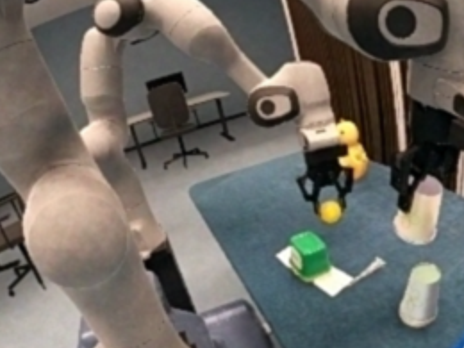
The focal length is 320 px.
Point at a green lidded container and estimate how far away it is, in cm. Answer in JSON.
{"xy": [309, 248], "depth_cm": 62.7}
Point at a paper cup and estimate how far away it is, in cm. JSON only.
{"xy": [418, 288], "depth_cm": 43.4}
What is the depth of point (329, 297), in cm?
59.5
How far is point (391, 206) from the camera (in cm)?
80.8
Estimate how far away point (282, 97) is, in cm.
58.7
